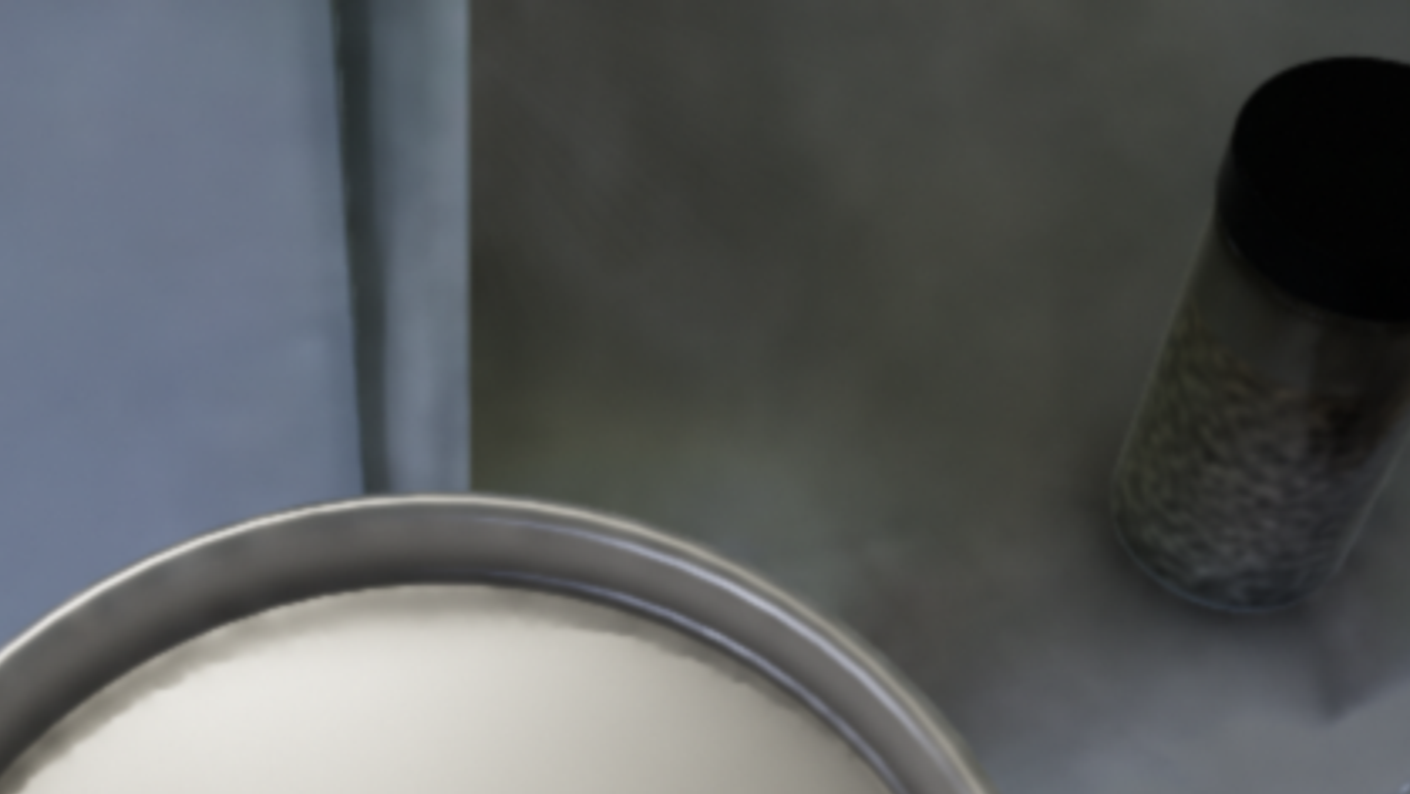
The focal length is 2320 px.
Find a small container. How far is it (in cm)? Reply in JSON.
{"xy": [1266, 486], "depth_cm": 37.7}
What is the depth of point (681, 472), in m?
0.42
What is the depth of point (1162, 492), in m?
0.39
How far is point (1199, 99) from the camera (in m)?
0.48
